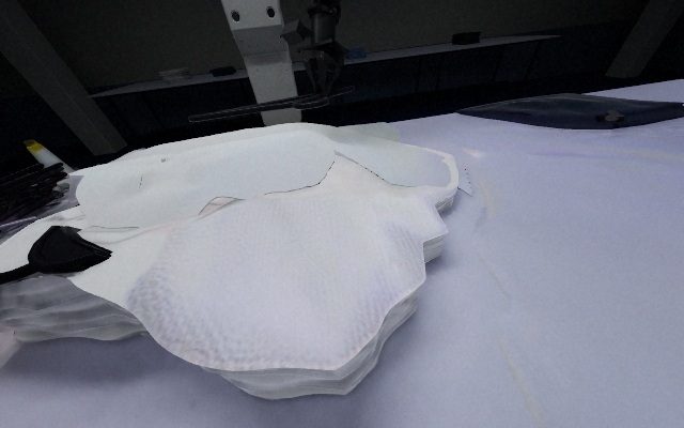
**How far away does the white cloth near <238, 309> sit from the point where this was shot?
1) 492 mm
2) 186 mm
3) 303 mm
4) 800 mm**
2

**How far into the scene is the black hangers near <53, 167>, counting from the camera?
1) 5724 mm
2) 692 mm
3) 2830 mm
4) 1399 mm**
2

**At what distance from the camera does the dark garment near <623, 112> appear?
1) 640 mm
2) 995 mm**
1

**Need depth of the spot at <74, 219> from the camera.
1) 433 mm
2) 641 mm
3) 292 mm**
3

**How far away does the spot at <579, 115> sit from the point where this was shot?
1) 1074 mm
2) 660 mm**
2

